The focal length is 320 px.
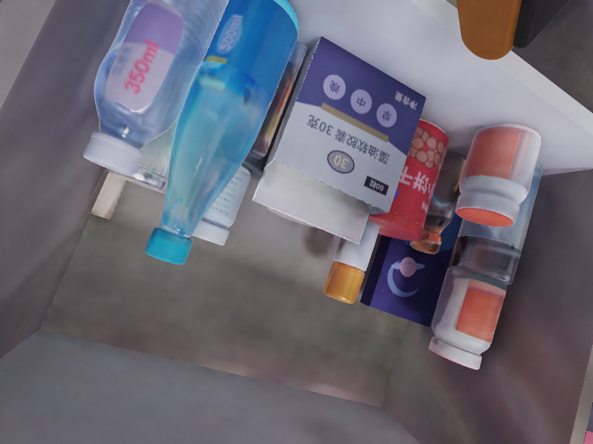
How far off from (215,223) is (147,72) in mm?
154

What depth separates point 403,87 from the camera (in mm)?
306

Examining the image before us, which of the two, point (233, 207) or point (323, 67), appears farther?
point (233, 207)

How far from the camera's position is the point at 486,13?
8.5 cm

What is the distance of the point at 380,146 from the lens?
0.976ft

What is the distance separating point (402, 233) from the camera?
366mm

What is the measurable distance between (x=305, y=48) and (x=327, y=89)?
5.3cm

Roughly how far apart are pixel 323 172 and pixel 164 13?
159 millimetres

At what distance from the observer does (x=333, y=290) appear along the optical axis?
0.351m

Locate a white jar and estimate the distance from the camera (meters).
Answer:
(465, 301), 0.342 meters

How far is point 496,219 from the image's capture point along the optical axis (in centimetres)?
31.1

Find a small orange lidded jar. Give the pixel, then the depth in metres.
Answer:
[503, 153], 0.300 metres

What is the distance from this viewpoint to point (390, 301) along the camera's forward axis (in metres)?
0.418

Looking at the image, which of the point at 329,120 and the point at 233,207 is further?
the point at 233,207

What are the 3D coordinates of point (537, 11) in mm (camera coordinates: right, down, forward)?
(58, -51, 78)

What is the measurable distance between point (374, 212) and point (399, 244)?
0.403 feet

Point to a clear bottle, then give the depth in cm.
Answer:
(150,42), 20.3 cm

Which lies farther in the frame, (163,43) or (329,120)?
(329,120)

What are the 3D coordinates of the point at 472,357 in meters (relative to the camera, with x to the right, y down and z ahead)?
(0.183, 0.141, 0.335)

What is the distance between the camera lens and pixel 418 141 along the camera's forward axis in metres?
0.347
